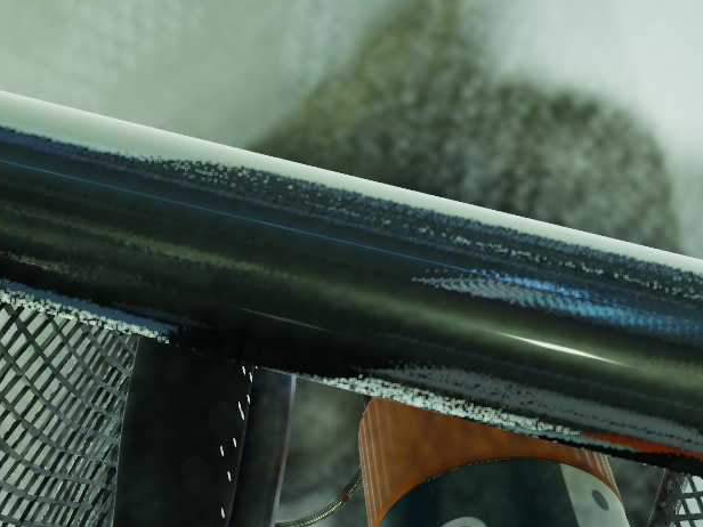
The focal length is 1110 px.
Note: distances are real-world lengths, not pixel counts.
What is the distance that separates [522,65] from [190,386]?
5.7 cm

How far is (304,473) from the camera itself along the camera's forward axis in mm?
144

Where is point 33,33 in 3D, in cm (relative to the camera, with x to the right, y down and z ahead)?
(-4.0, -2.9, 13.7)

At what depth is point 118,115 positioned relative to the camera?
0.454 feet

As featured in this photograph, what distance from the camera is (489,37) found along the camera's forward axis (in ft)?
0.443

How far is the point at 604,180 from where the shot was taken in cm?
13.8

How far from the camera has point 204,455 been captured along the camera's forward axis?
11.1cm

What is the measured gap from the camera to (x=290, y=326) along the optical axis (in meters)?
0.029

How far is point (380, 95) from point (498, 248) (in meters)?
0.110

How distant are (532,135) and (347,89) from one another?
0.023m

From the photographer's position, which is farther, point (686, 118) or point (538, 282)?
point (686, 118)

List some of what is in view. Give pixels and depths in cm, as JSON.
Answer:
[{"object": "mesh container", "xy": [357, 269], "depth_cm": 2.8}]

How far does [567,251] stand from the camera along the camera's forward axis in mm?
30

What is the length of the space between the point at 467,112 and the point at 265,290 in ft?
0.366

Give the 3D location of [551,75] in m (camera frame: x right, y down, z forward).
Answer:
(0.024, -0.023, 0.136)

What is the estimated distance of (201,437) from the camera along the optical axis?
0.366ft
